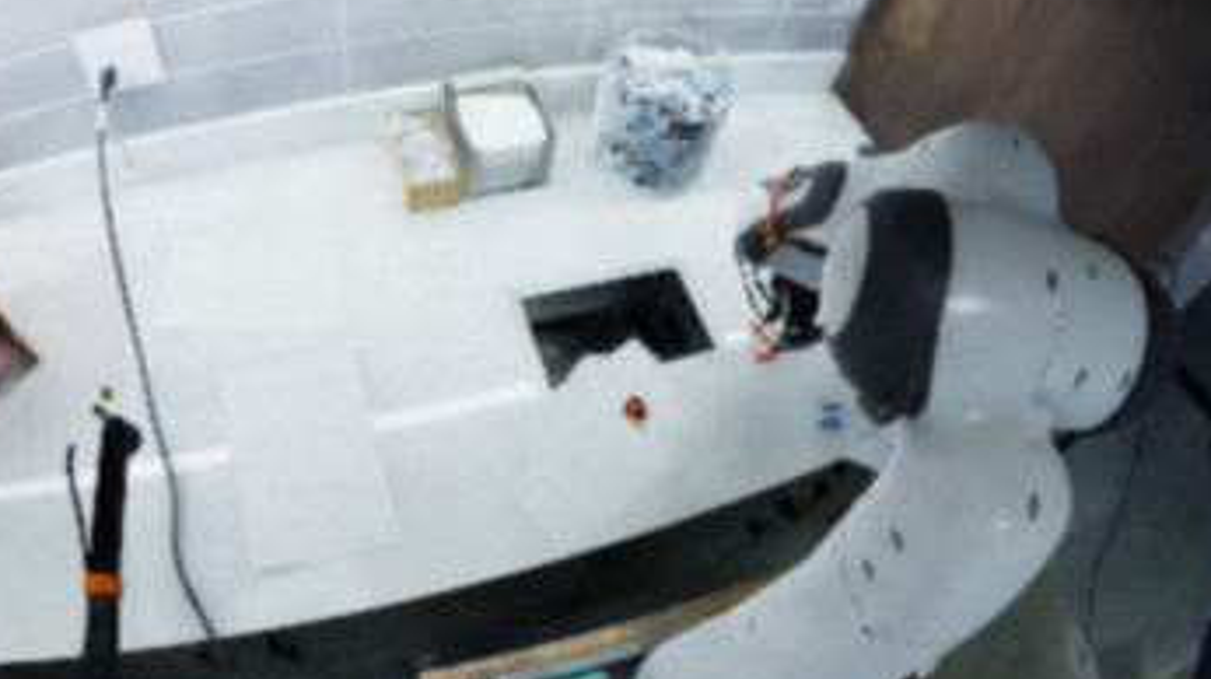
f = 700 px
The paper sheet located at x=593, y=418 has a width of 17.8 cm.
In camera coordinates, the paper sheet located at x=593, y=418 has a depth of 90.3 cm.
